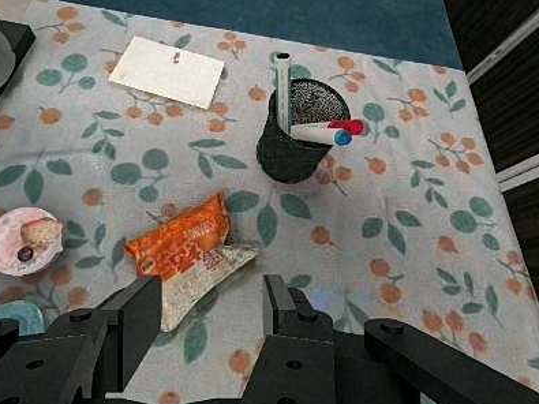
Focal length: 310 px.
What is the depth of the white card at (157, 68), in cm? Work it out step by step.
Physical size ≈ 14.1 cm
Edges: (121, 58), (216, 85)
Apparent size = √((216 - 121)² + (85 - 58)²) = 99 px
Distance from the camera = focal length × physical size / apparent size = 310 × 14.1 / 99 = 44.2 cm
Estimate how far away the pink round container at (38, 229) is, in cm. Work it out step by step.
Physical size ≈ 6.5 cm
Edges: (23, 207), (23, 273)
Apparent size = 273 - 207 = 66 px
Distance from the camera = focal length × physical size / apparent size = 310 × 6.5 / 66 = 30.5 cm
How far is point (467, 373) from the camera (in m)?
0.06
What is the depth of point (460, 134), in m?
0.47
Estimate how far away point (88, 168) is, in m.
0.37
